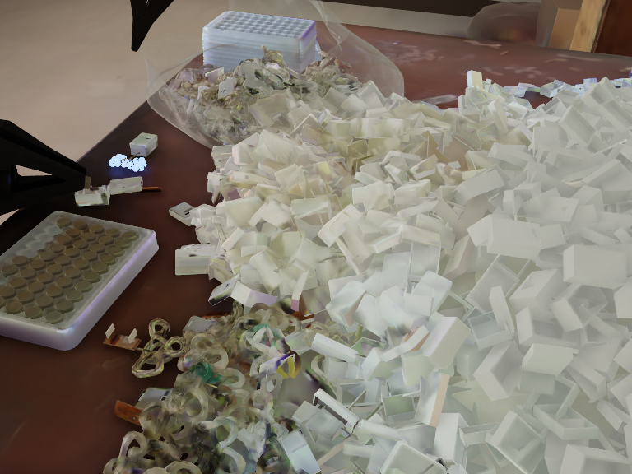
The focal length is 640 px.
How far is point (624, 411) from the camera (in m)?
0.322
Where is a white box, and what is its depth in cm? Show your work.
Location: (100, 197)
Endpoints: (75, 202), (143, 182)
Size in pixels = sqrt((143 - 75)^2 + (202 - 182)^2) = 71 px
True size ≈ 6.1 cm
Depth = focal length * true size / size in pixels = 640 * 6.1 / 71 = 55.0 cm
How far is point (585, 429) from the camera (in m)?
0.305
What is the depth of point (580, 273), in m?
0.324
